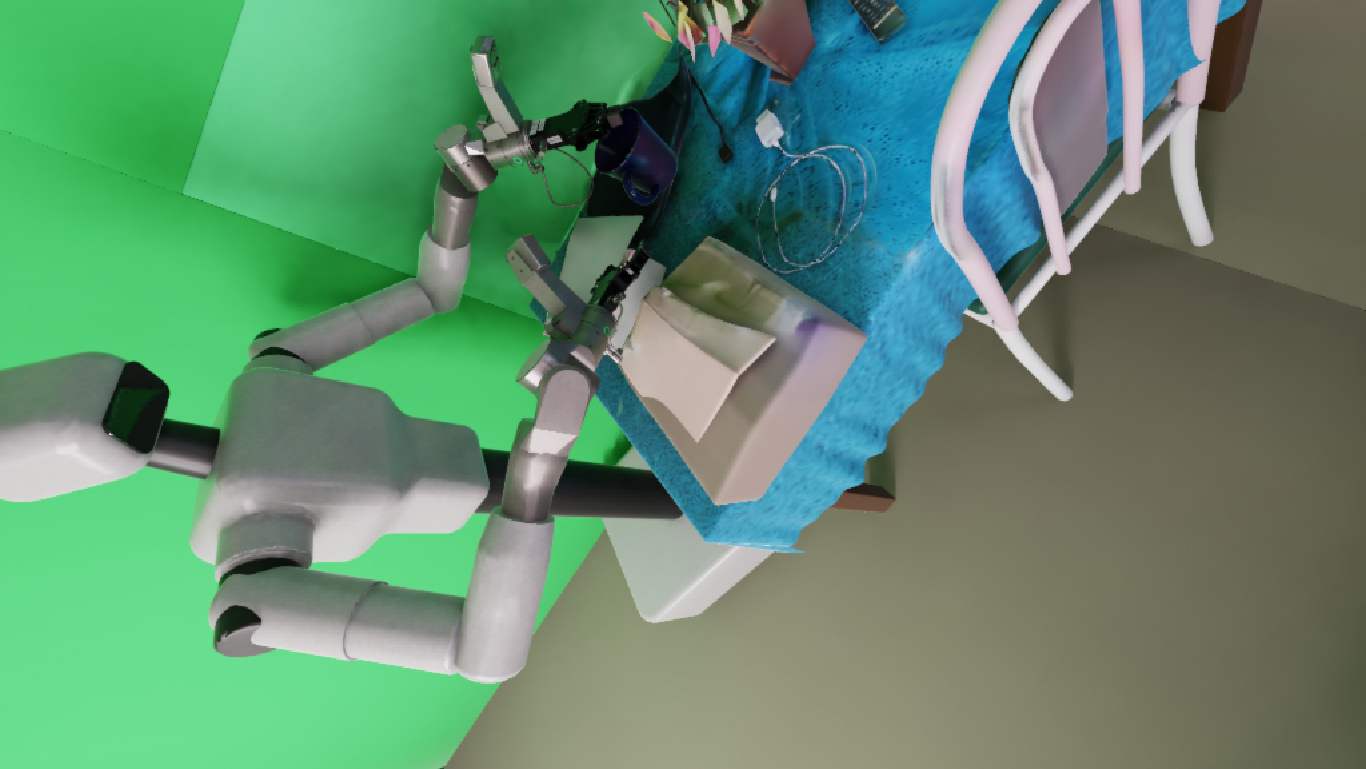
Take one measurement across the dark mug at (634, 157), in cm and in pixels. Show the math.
Physical span: about 8.6 cm
Opposite edges: (615, 177), (657, 135)
Apparent span = sqrt((657 - 615)^2 + (177 - 135)^2) = 59 px
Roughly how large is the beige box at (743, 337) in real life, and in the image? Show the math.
Physical span: about 26.9 cm
Opposite edges: (671, 443), (783, 280)
Apparent span = sqrt((783 - 671)^2 + (443 - 280)^2) = 198 px
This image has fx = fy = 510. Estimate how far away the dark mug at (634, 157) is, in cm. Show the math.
Depth = focal length * physical span / apparent span = 510 * 8.6 / 59 = 74.3 cm
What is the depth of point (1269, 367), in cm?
91.5
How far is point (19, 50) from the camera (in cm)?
66.4
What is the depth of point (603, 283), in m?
0.740
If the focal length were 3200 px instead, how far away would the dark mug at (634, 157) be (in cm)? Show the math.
Depth = focal length * physical span / apparent span = 3200 * 8.6 / 59 = 466.4 cm
